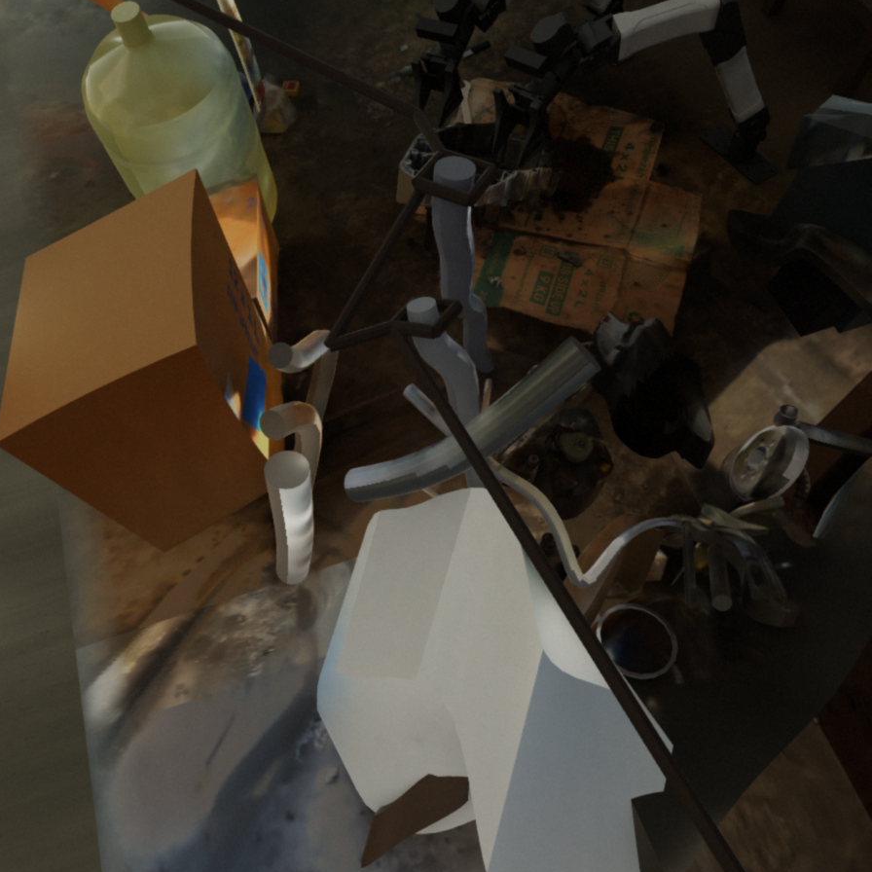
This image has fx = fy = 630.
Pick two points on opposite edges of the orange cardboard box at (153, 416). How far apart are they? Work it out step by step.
Actual span: about 58.1 cm
Opposite edges: (60, 239), (211, 525)
Span in the image = sqrt((211 - 60)^2 + (525 - 239)^2) = 323 px
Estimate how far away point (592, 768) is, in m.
0.75
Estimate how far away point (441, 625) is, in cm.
85.0
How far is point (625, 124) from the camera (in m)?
1.58
